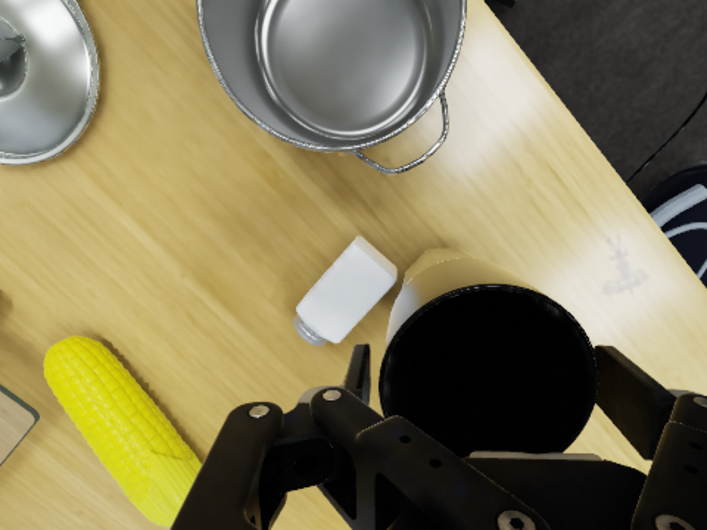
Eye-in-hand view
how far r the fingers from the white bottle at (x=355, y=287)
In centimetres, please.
The fingertips are 8.6 centimeters from the white bottle at (x=355, y=287).
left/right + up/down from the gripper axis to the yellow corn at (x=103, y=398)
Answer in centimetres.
The alignment correction needed for the yellow corn at (x=103, y=398) in the gripper's own frame is 21.7 centimeters left and 6.5 centimeters down.
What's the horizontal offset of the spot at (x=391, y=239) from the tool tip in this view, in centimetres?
Approximately 3.7 centimeters left.
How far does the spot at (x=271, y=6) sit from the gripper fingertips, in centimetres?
Distance is 21.8 centimeters.
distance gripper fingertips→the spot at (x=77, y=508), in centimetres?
Around 35.1 centimeters to the spot at (x=77, y=508).
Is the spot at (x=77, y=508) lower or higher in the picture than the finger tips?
The spot at (x=77, y=508) is lower in the picture.
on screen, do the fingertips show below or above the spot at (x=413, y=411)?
In the image, the fingertips are above the spot at (x=413, y=411).
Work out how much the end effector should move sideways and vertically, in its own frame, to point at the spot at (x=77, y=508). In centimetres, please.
The sideways and vertical offset from the gripper's axis to the spot at (x=77, y=508) is 28.2 centimeters left and 18.4 centimeters down.
